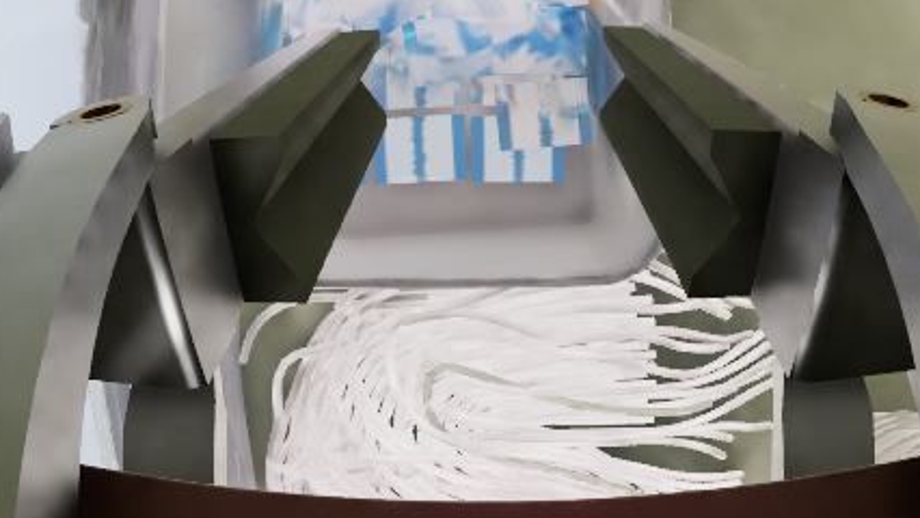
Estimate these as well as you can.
up/down move to align with the small striped packet located at (521, 111) (tool frame):
Down by 1.2 inches
pixel (512, 22) fingertip range:
3.5 inches
lateral correction for the small striped packet located at (521, 111):
Right
the small striped packet located at (521, 111) ahead of fingertips along the approach axis:
3.2 inches
